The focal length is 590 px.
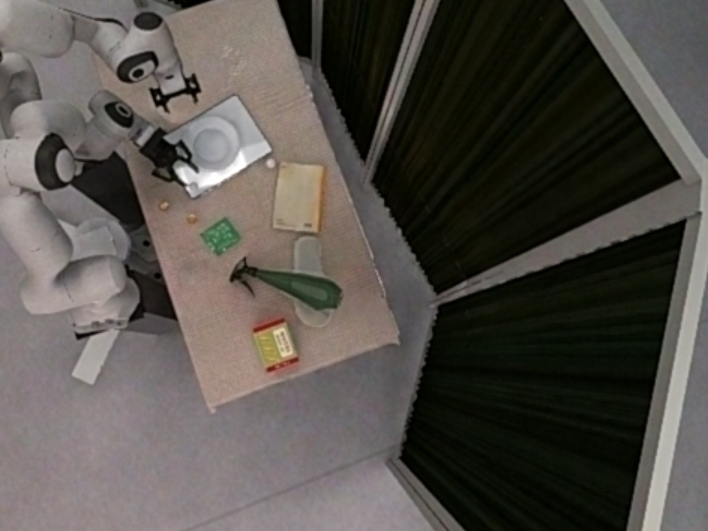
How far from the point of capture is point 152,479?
234.8 cm

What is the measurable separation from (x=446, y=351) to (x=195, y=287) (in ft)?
2.868

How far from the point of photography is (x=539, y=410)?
3.899 ft

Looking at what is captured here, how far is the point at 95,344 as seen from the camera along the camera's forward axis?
7.828 feet

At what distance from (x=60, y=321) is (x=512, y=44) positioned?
2.113 metres

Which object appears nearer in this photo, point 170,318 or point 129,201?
point 170,318

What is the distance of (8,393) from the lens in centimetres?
234.8

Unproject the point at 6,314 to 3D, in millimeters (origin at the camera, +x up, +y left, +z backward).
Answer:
(-207, 1467, -2394)

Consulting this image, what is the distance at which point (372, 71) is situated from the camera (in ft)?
6.067

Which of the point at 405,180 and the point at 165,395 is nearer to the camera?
the point at 405,180

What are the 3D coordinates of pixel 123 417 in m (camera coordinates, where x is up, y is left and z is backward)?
(-0.627, 0.947, -2.374)

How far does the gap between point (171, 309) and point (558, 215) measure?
4.709 ft

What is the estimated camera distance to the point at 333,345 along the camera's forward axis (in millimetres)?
1776

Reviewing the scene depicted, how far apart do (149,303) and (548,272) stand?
1.175 meters

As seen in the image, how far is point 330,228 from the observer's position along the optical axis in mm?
1828

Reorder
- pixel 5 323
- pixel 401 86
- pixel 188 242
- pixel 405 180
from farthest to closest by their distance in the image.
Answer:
pixel 5 323, pixel 405 180, pixel 188 242, pixel 401 86

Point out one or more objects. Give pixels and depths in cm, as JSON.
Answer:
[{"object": "white plate", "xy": [216, 149], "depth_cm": 183.0}, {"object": "cream book", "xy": [291, 213], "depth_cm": 181.9}, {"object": "whiteboard", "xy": [243, 123], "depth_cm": 185.1}, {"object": "green spray bottle", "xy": [309, 293], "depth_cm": 169.9}]

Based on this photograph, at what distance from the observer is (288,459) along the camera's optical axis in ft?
7.893
